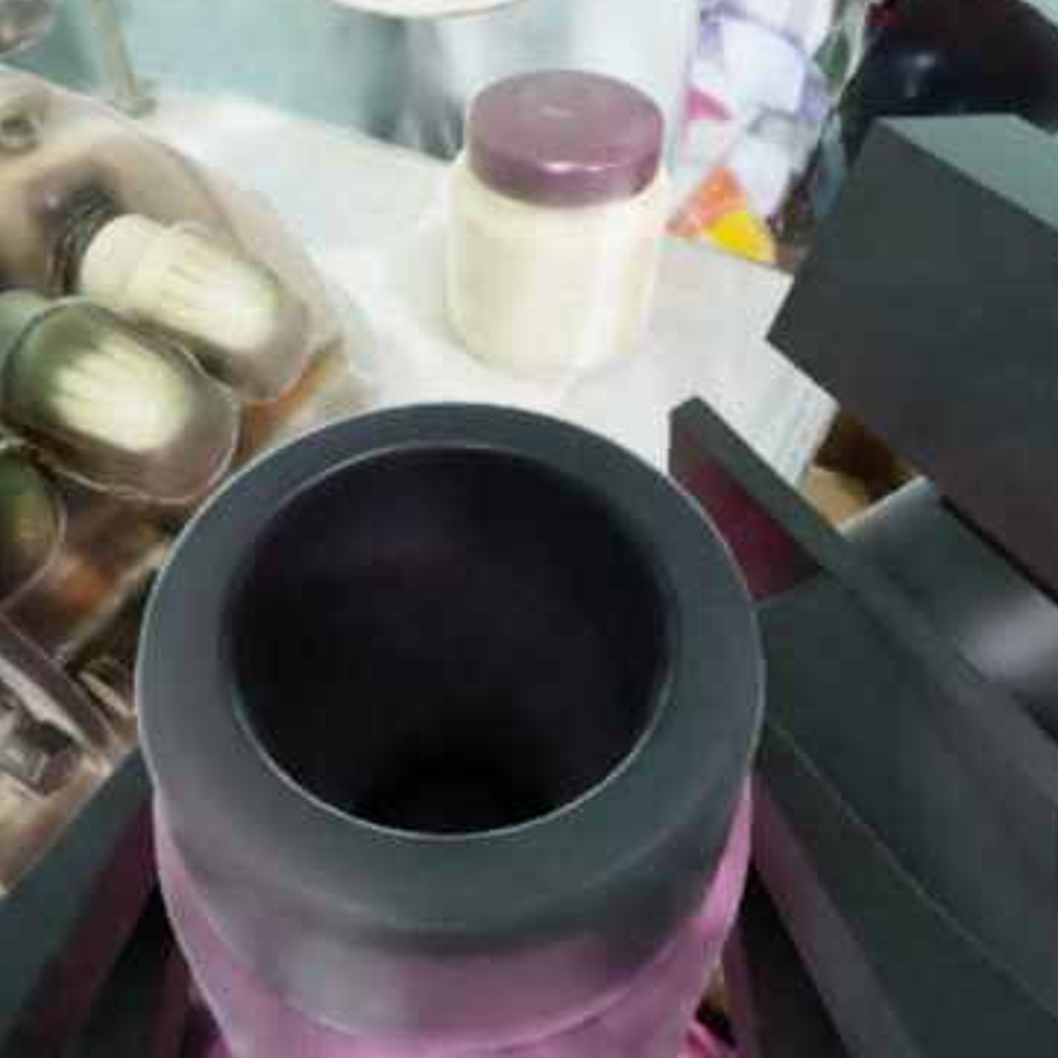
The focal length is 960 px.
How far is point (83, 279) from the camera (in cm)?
18.4
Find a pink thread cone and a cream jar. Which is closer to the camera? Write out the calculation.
Pink thread cone: pixel (382, 672), depth ≈ 10.1 cm
Cream jar: pixel (572, 306), depth ≈ 39.6 cm
Depths: 10.1 < 39.6
Answer: pink thread cone
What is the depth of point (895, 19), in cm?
172.4
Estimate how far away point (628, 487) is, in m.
0.073
